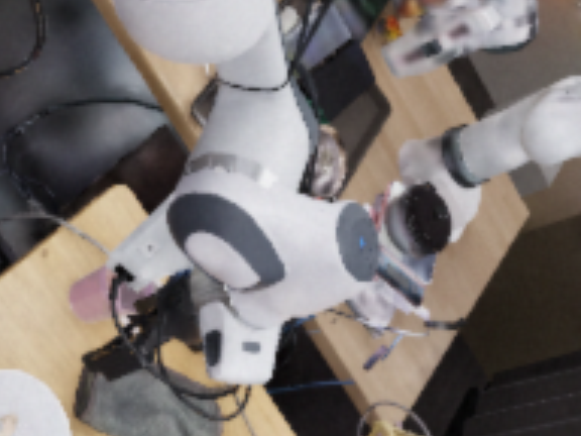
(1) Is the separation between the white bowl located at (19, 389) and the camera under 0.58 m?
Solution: no
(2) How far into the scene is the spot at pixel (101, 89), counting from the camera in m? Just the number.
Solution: 2.66
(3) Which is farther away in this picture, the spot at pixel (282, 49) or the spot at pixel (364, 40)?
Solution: spot at pixel (364, 40)
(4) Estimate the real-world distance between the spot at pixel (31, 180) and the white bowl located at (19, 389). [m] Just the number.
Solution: 1.12
